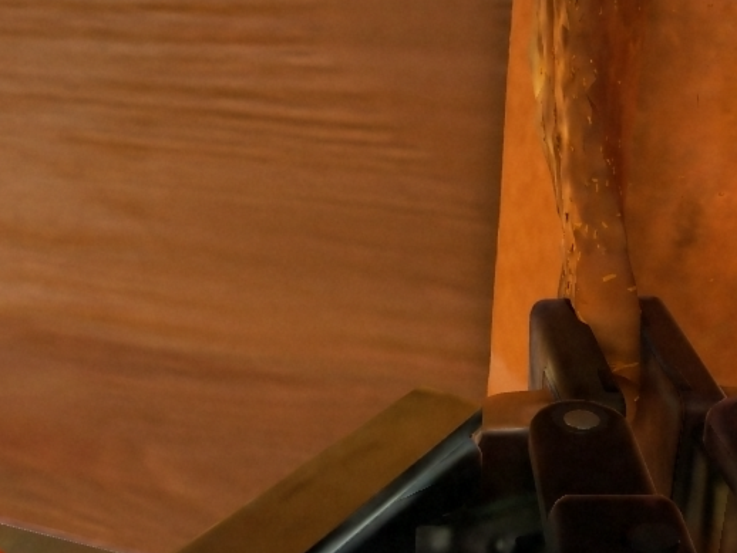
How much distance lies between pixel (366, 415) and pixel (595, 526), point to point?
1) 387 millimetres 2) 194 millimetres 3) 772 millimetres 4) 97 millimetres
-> 2) 194 millimetres
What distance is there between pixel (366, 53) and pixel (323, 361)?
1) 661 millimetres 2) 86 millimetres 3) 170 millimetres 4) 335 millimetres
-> 2) 86 millimetres
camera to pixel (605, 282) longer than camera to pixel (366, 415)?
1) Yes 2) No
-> 2) No
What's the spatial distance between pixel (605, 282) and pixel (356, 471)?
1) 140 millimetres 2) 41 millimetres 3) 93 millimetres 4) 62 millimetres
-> 4) 62 millimetres
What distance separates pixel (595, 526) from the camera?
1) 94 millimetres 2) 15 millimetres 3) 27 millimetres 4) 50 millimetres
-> 1) 94 millimetres
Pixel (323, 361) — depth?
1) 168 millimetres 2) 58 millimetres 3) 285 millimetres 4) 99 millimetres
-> 3) 285 millimetres
